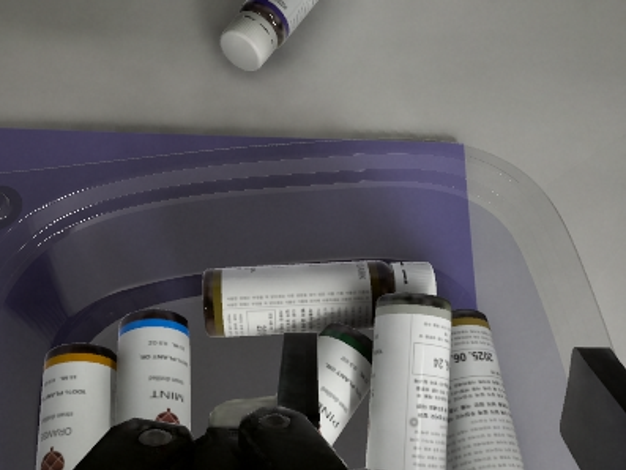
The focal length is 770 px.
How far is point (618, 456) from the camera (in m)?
0.138
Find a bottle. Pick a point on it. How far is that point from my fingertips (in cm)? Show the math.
Where the fingertips would meet: at (433, 374), depth ≈ 17.3 cm
Bottle: at (424, 366), depth ≈ 22.8 cm
Ahead = object depth − fingertip depth = 22.8 − 17.3 = 5.5 cm
Right of the fingertips ≈ 0.8 cm
Down from the fingertips ≈ 0.4 cm
Distance = √(ahead² + right² + down²) = √(5.5² + 0.8² + 0.4²) = 5.6 cm
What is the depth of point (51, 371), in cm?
24.3
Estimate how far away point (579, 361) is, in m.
0.160
